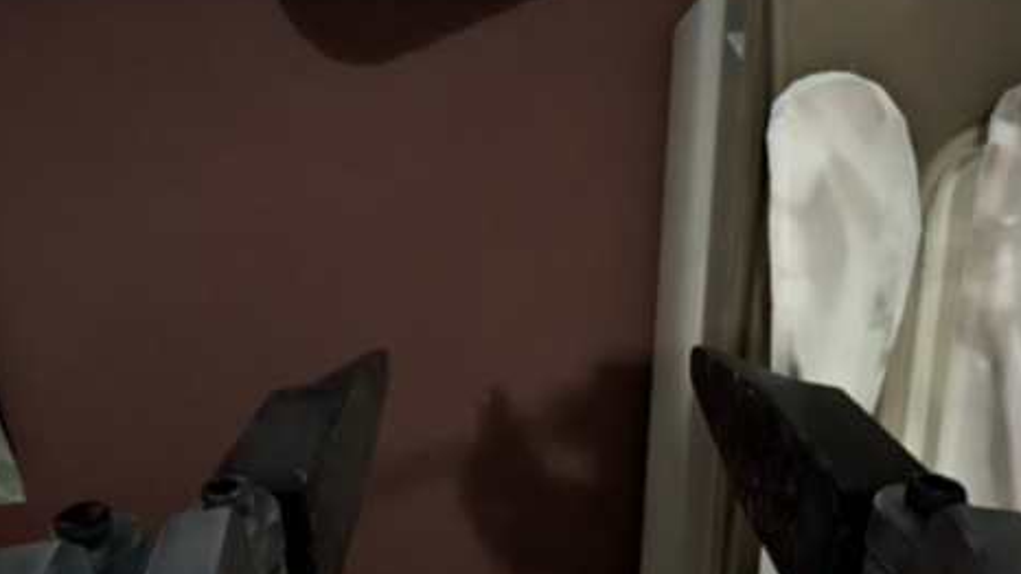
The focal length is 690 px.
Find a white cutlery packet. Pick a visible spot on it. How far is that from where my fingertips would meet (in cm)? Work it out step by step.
Where the fingertips would meet: pixel (538, 357), depth ≈ 13.7 cm
White cutlery packet: pixel (838, 312), depth ≈ 15.4 cm
Forward = object depth − fingertip depth = 15.4 − 13.7 = 1.7 cm
Right of the fingertips ≈ 6.8 cm
Down from the fingertips ≈ -1.0 cm
Total distance = √(forward² + right² + down²) = √(1.7² + 6.8² + (-1.0)²) = 7.1 cm
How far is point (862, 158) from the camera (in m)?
0.15
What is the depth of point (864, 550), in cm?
7.9
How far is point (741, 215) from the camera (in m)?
0.17
